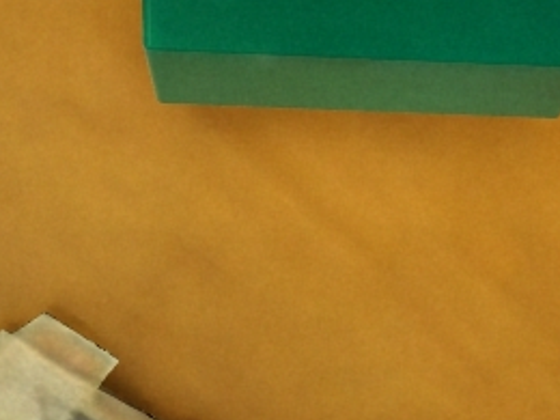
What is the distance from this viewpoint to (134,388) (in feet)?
0.591

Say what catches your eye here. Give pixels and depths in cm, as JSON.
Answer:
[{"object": "post", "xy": [37, 406], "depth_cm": 17.8}]

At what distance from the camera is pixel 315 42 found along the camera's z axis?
11.3cm

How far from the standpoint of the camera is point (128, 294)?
0.172 m

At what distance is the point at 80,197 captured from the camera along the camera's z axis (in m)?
0.165

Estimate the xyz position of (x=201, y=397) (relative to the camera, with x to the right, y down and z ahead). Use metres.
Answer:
(-0.010, 0.024, 0.181)

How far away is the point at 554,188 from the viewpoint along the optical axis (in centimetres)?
16.4

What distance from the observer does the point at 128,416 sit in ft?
0.588

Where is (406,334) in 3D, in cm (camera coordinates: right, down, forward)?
(1.6, 1.6, 17.5)

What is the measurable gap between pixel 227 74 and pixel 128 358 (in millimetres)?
67

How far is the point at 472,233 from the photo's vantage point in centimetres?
16.7

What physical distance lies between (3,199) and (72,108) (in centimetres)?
1.5

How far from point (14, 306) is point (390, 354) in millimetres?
47

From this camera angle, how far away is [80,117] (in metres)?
0.159
